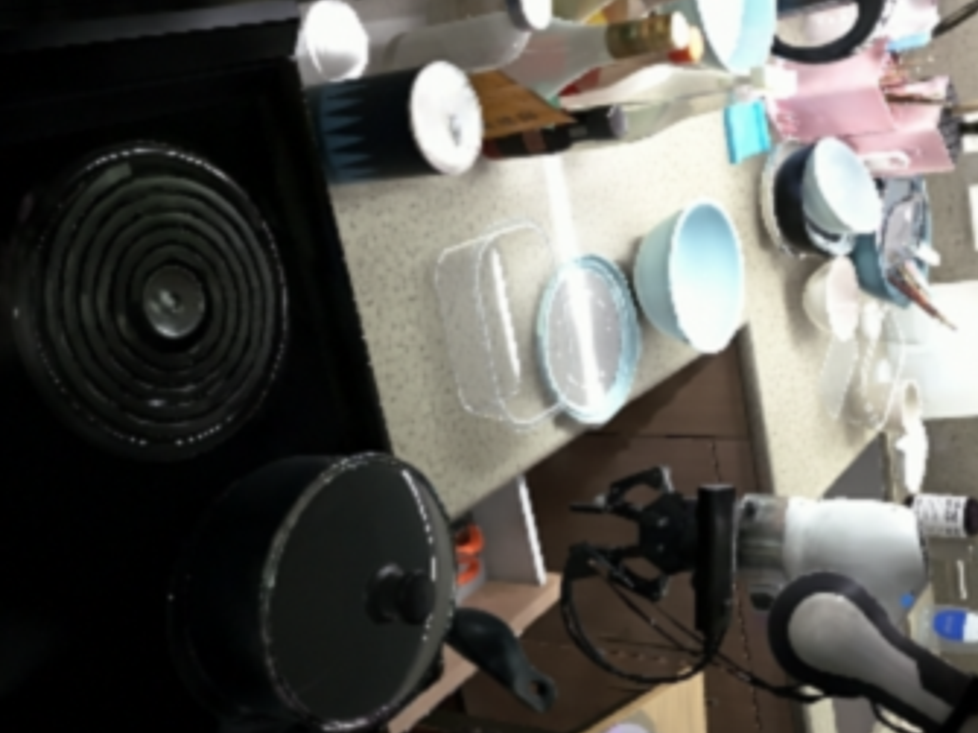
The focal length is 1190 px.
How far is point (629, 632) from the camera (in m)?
2.03
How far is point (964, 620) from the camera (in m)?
2.28
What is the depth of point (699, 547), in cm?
109.1
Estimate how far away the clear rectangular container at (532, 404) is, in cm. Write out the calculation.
True size ~ 20.1 cm
Edge pixels: (486, 227), (527, 431)
Apparent size = sqrt((527 - 486)**2 + (431 - 227)**2) = 208 px
Distance = focal length * true size / apparent size = 1190 * 20.1 / 208 = 115.0 cm
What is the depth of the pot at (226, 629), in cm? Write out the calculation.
True size ~ 16.5 cm
Edge pixels: (233, 701), (274, 461)
Apparent size = sqrt((274 - 233)**2 + (701 - 461)**2) = 243 px
Distance = focal length * true size / apparent size = 1190 * 16.5 / 243 = 80.8 cm
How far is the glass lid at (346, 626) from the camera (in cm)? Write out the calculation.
True size ~ 19.5 cm
Edge pixels: (312, 729), (402, 458)
Apparent size = sqrt((402 - 312)**2 + (729 - 458)**2) = 286 px
Distance = focal length * true size / apparent size = 1190 * 19.5 / 286 = 81.1 cm
